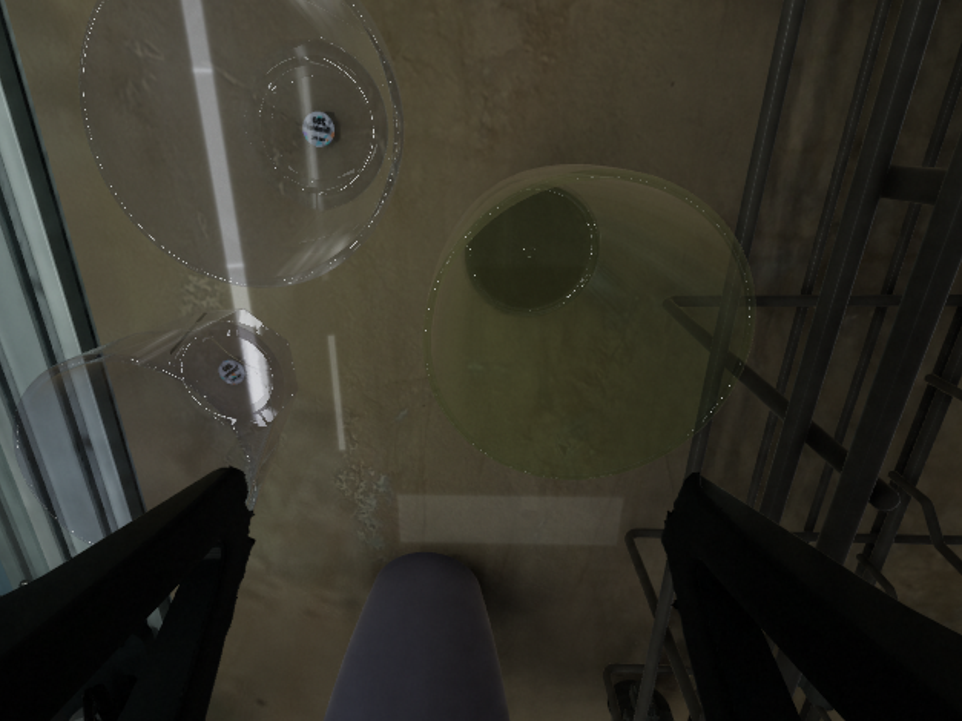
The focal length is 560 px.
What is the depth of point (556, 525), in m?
0.298
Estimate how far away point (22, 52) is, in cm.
21.7
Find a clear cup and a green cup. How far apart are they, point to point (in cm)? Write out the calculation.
Clear cup: pixel (292, 102), depth ≈ 21.2 cm
Green cup: pixel (619, 267), depth ≈ 21.2 cm
Difference in the image plane ≈ 13.9 cm
Depth difference = 21.2 − 21.2 = 0.0 cm
Straight-line distance = √(difference in the image plane² + depth difference²) = √(13.9² + 0.0²) = 13.9 cm
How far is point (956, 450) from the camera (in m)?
0.267
